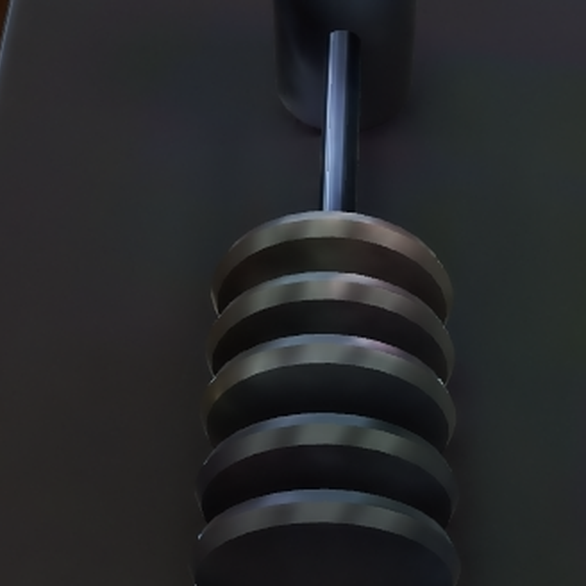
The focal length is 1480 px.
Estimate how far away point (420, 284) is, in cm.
20.0
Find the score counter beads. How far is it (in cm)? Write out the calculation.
Location: (385, 558)
Endpoints: (207, 526), (446, 526)
Span in pixels = 446 − 207 = 239 px
True span ≈ 2.8 cm
Distance = focal length × true span / span in pixels = 1480 × 2.8 / 239 = 17.3 cm
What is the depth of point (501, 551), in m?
0.211
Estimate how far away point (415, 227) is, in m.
0.242
